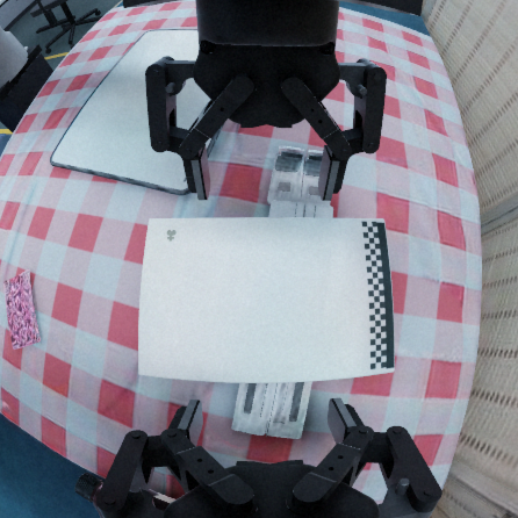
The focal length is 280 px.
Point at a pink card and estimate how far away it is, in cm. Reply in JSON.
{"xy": [14, 290], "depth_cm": 24.4}
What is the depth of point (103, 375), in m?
0.224
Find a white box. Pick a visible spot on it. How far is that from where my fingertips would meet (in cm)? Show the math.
Where the fingertips would meet: at (265, 408), depth ≈ 16.6 cm
White box: at (198, 314), depth ≈ 18.3 cm
Forward = object depth - fingertip depth = 18.3 - 16.6 = 1.7 cm
Right of the fingertips ≈ -4.7 cm
Down from the fingertips ≈ -6.4 cm
Total distance = √(forward² + right² + down²) = √(1.7² + (-4.7)² + (-6.4)²) = 8.1 cm
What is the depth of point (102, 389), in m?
0.219
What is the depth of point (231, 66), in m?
0.126
